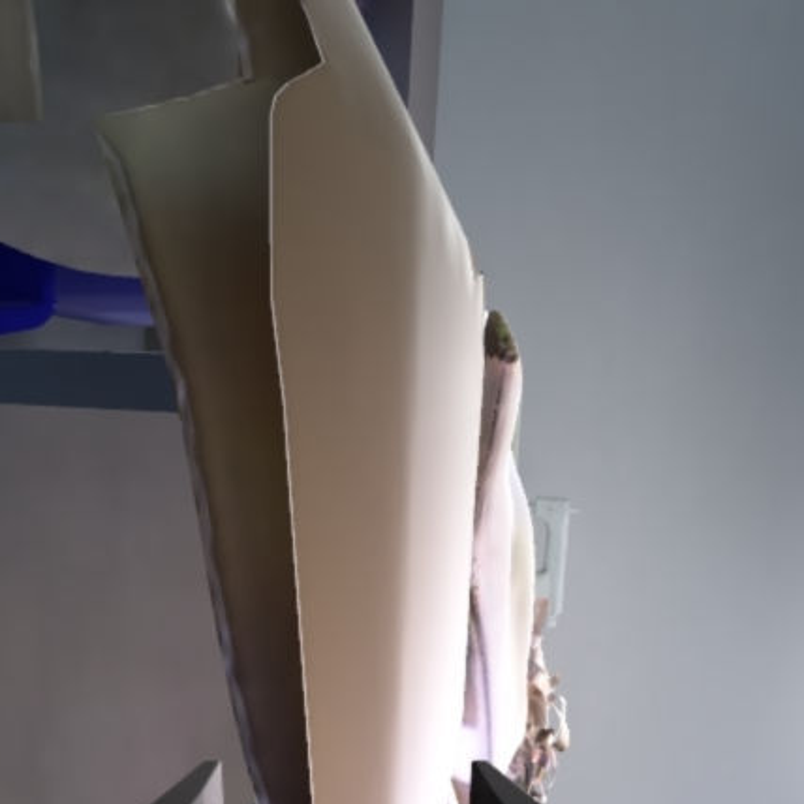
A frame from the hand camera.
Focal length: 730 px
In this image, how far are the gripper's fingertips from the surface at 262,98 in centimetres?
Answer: 15.8
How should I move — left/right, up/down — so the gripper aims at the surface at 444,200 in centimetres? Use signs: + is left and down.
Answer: (-3.8, -12.1)
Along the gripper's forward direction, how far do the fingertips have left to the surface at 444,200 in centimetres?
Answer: 17.9
